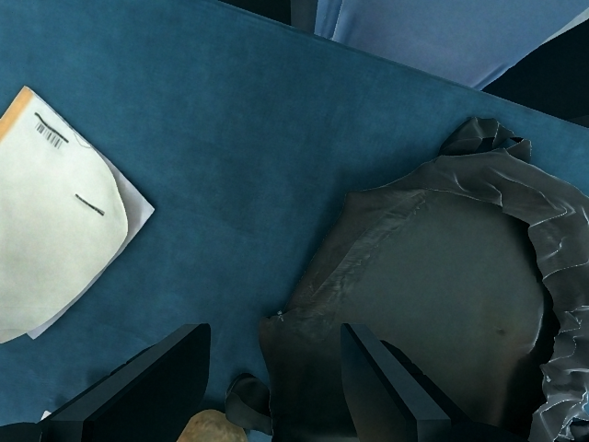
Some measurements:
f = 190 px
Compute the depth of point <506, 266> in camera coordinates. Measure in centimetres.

19.2

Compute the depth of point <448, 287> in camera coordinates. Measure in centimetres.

19.9

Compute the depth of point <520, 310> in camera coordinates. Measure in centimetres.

20.2

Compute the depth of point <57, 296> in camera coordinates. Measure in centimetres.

20.2

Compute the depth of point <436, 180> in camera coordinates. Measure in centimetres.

13.4

